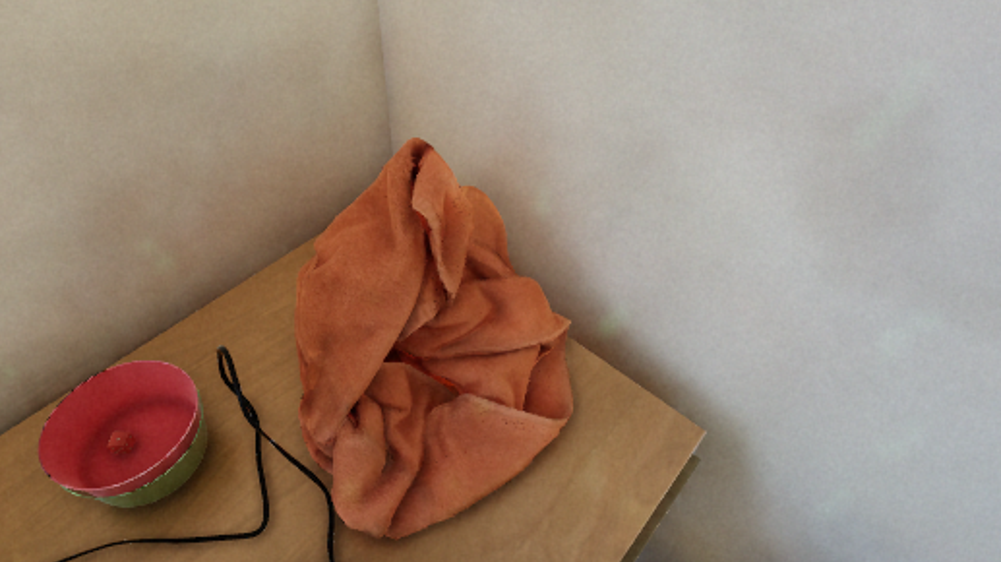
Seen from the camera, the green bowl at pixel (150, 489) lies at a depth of 457 millimetres.
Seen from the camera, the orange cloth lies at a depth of 507 millimetres.
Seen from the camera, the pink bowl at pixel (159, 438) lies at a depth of 508 millimetres.
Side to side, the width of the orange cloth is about 235 millimetres.
